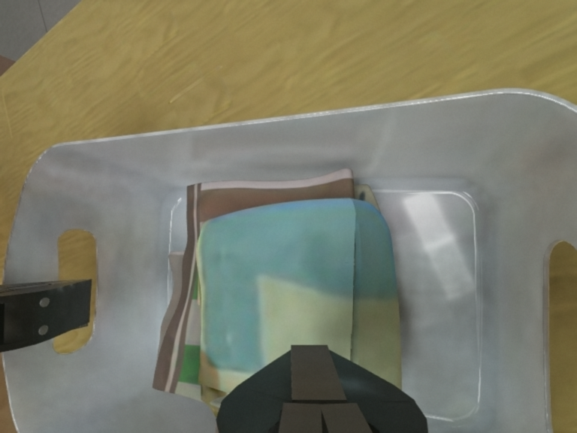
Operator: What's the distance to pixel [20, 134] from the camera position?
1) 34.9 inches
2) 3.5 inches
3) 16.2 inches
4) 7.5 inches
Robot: 3) 16.2 inches
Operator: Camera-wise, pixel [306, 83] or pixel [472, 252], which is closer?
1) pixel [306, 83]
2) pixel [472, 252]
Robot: 2) pixel [472, 252]
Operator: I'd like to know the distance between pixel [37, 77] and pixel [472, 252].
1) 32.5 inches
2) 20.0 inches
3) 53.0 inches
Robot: 2) 20.0 inches
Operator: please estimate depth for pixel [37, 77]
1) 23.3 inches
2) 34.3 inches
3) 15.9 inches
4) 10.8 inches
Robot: 3) 15.9 inches
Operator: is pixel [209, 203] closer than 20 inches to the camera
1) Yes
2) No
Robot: 1) Yes
